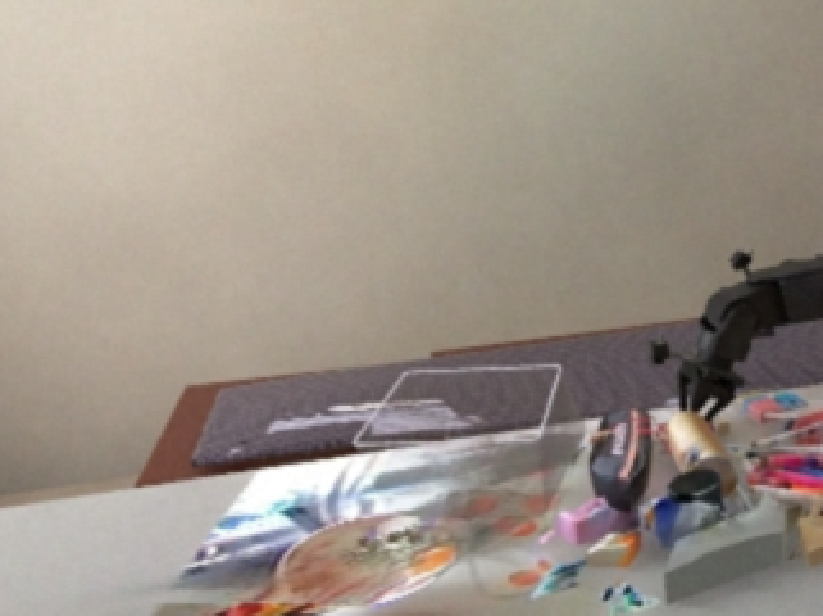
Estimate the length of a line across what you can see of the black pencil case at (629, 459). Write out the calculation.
Real span ~ 8.7 cm
Endpoints: (590, 459), (653, 459)
Span in the image = 653 - 590 = 63 px
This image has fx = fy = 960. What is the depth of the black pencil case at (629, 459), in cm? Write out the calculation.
Distance = focal length * real span / span in the image = 960 * 8.7 / 63 = 132.6 cm
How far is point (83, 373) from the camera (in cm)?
249.6
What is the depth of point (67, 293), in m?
2.433
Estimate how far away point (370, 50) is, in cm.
237.1
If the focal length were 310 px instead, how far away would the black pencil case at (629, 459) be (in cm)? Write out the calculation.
Distance = focal length * real span / span in the image = 310 * 8.7 / 63 = 42.8 cm
